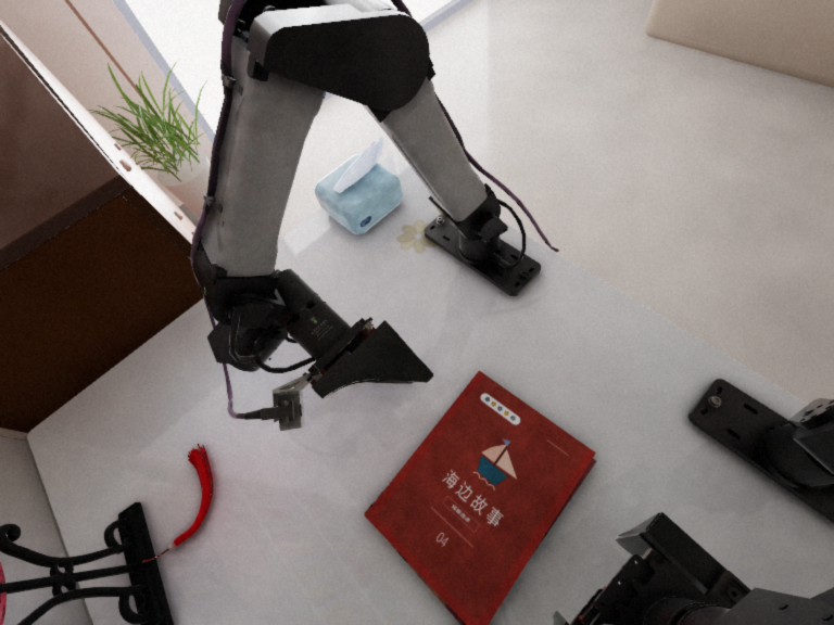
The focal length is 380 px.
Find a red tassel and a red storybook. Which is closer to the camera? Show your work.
Red tassel: at (205, 484), depth ≈ 50.3 cm
Red storybook: at (488, 462), depth ≈ 45.1 cm
Compare the depths: 45.1 < 50.3
Closer to the camera: red storybook
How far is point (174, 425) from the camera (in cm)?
56.0
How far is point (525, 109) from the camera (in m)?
1.931
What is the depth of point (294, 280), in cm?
44.2
